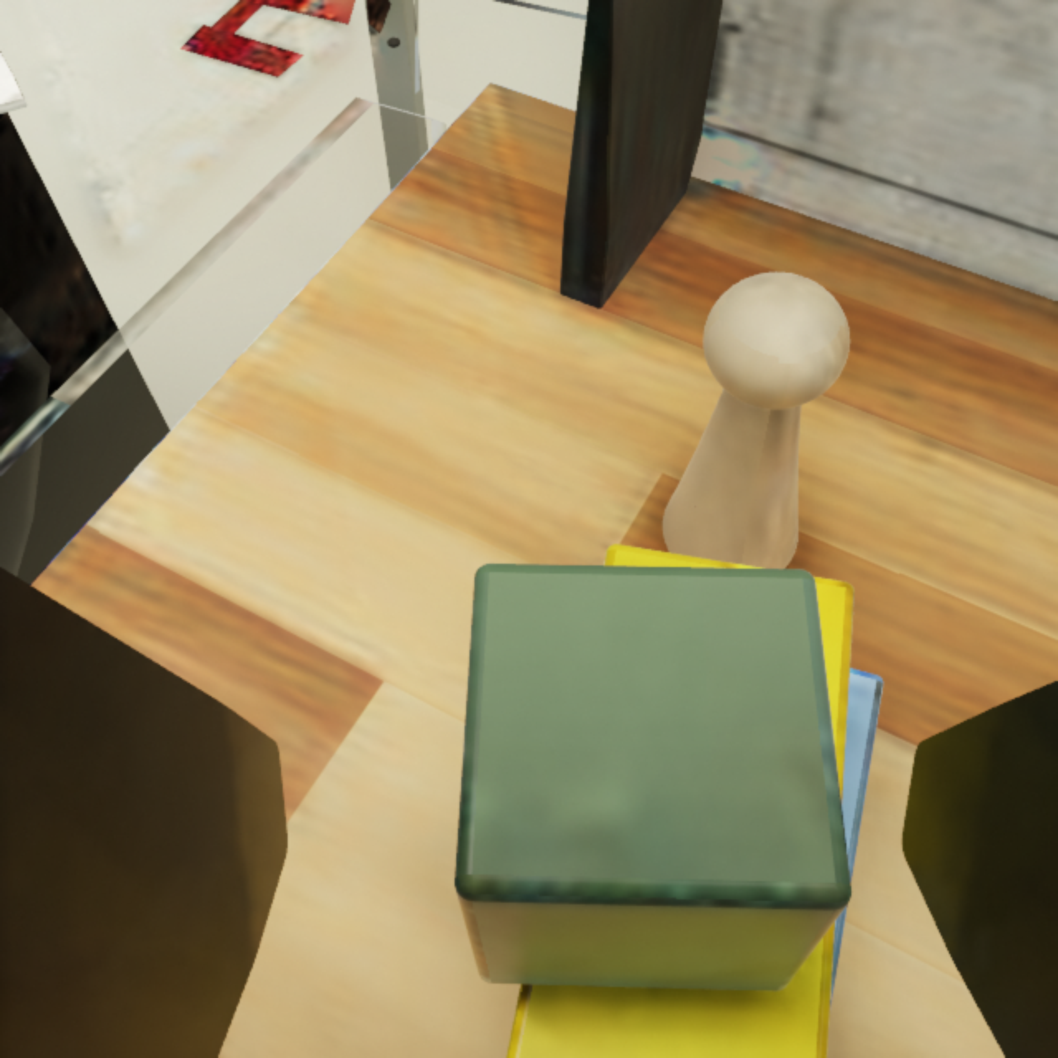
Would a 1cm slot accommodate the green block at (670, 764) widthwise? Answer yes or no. No.
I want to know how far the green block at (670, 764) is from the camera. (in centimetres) Close to 8.8cm.
